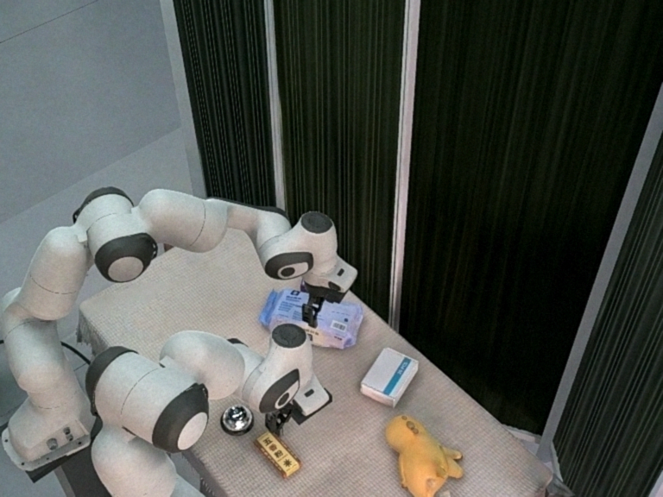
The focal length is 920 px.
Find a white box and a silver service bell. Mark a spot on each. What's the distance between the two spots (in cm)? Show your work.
White box: at (388, 385), depth: about 223.0 cm
Silver service bell: at (240, 423), depth: about 217.9 cm
Gap across the image: about 36.3 cm
Depth gap = 223.0 - 217.9 = 5.1 cm
Distance = sqrt(gap across the image^2 + depth gap^2) = sqrt(36.3^2 + 5.1^2) = 36.7 cm
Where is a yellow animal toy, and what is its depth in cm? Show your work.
Pixel: (420, 468)
Edges: (385, 437), (445, 480)
Apparent span = sqrt((445 - 385)^2 + (480 - 437)^2) = 74 px
True span: about 17.1 cm
Distance = focal length * true span / apparent span = 920 * 17.1 / 74 = 212.6 cm
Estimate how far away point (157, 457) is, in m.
1.503
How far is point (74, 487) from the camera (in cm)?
226.8
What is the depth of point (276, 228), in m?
2.049
